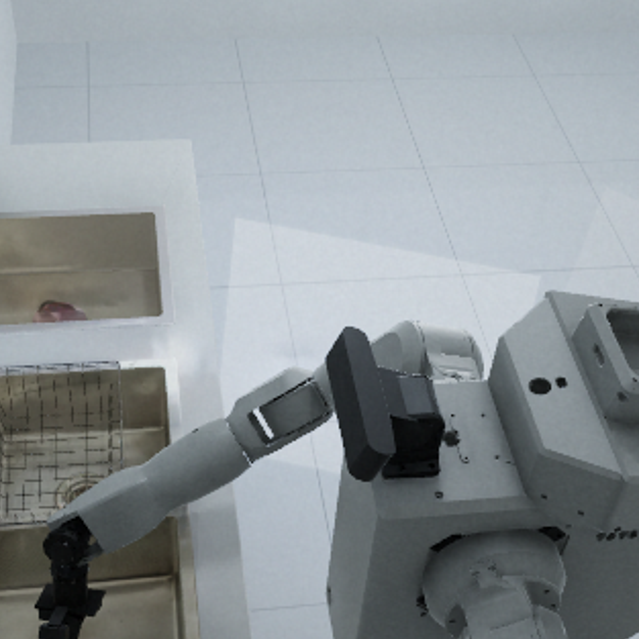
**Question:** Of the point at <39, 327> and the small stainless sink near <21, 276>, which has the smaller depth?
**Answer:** The point at <39, 327>.

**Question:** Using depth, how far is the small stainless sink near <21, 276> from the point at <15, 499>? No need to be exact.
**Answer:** 63 cm.

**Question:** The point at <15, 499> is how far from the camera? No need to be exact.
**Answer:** 203 cm.

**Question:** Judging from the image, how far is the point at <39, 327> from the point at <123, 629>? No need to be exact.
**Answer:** 64 cm.

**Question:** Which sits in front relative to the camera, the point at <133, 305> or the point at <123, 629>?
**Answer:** The point at <123, 629>.

